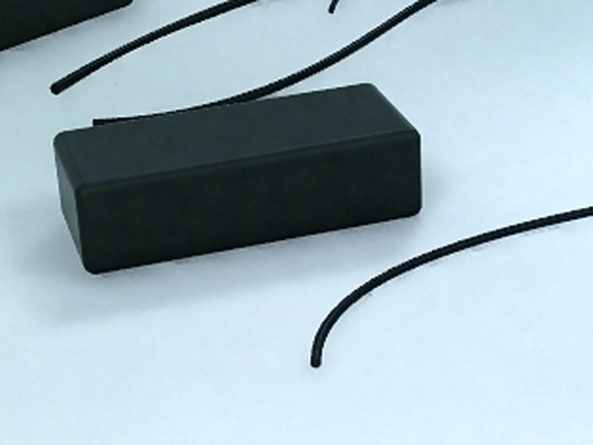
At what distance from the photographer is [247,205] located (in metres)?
0.491

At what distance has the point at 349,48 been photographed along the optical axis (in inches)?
25.36

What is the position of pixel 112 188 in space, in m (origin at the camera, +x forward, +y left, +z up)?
(0.476, 0.055, 0.010)

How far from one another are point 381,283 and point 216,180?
0.194 ft

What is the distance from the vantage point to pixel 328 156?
1.613 feet

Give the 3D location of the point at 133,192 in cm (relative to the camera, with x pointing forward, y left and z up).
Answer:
(47.7, 4.9, 0.9)

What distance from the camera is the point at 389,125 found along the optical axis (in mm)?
502

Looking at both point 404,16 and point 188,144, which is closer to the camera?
point 188,144

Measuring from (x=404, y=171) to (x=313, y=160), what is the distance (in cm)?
3.1

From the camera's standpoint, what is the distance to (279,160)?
1.600ft

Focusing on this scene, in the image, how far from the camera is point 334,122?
1.662 feet

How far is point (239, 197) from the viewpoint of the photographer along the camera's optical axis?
0.489 m

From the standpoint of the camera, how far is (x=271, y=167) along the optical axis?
0.488 metres

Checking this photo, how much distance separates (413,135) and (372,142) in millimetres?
14

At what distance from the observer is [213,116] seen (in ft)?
1.692

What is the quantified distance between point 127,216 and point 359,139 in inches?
2.97

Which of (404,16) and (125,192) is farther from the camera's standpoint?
(404,16)

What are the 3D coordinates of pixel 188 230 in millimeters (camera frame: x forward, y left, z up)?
(488, 33, -2)

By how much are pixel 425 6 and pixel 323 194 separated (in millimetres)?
215

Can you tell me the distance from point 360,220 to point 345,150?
25mm

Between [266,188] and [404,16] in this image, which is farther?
[404,16]
